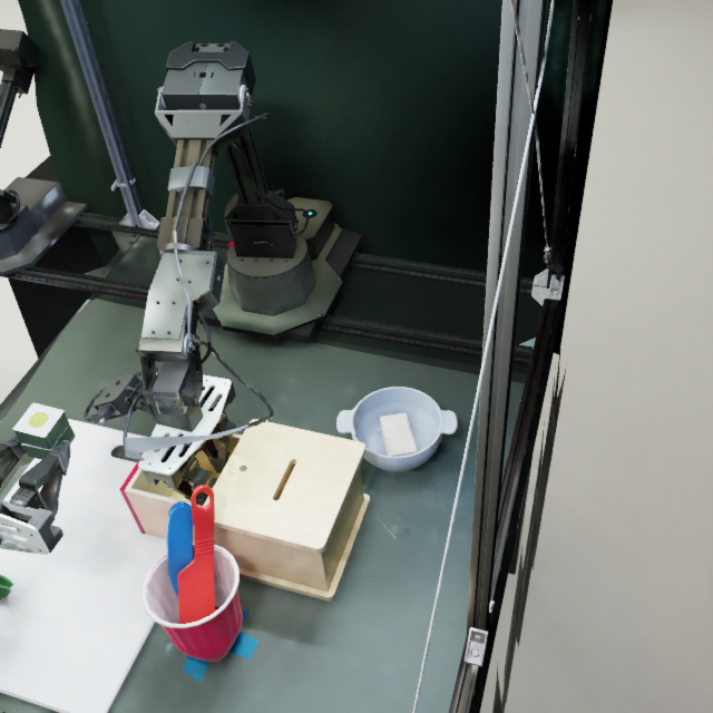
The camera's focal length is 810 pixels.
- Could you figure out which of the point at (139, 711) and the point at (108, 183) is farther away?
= point at (108, 183)
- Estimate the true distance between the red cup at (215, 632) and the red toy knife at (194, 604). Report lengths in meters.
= 0.044
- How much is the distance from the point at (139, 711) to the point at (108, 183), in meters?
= 0.950
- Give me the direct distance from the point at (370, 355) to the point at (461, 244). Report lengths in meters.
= 0.248
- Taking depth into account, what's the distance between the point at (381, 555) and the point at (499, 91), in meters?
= 0.656
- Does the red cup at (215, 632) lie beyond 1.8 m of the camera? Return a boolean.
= false
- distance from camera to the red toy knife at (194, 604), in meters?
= 0.861
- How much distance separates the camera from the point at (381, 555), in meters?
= 0.967
